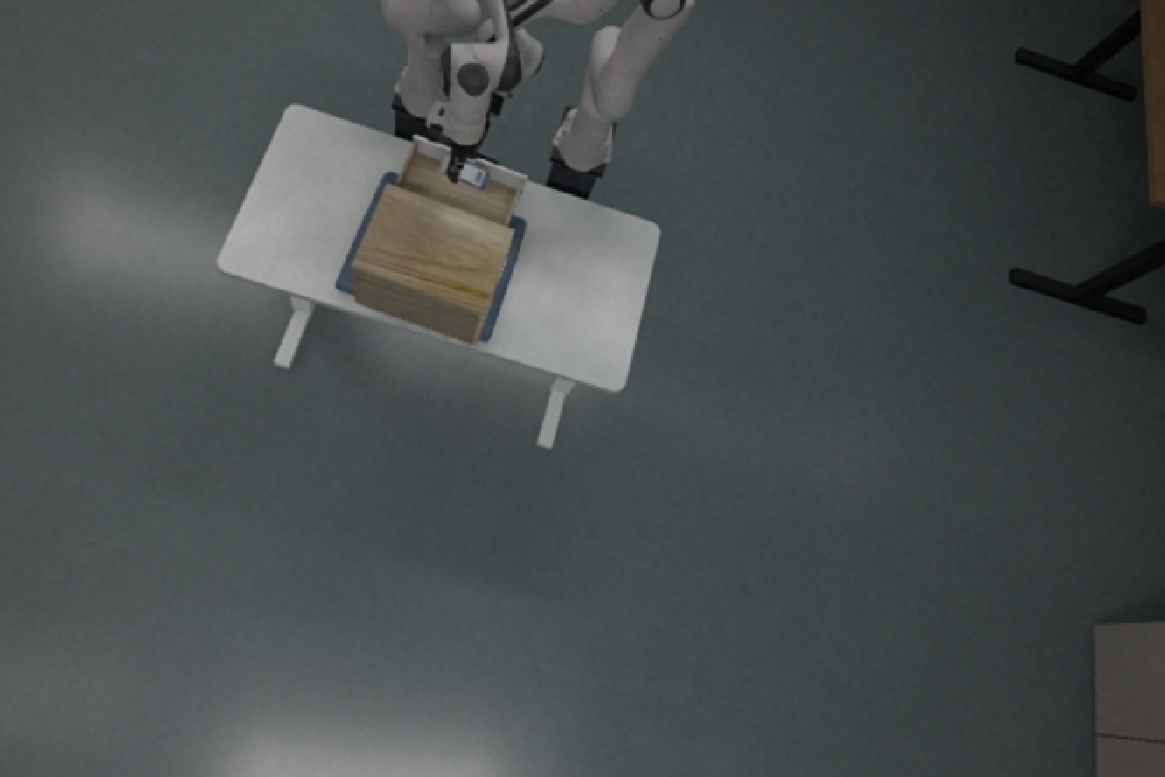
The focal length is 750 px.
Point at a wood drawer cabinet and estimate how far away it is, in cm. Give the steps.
Location: (466, 235)
Endpoints: (373, 213), (506, 260)
Size in the image = √((506 - 373)² + (260 - 213)²) = 141 px
Actual size ≈ 35.0 cm
Depth = focal length × actual size / size in the image = 750 × 35.0 / 141 = 186.2 cm
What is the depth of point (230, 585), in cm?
247.4
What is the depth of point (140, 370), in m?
2.641
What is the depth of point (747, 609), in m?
2.723
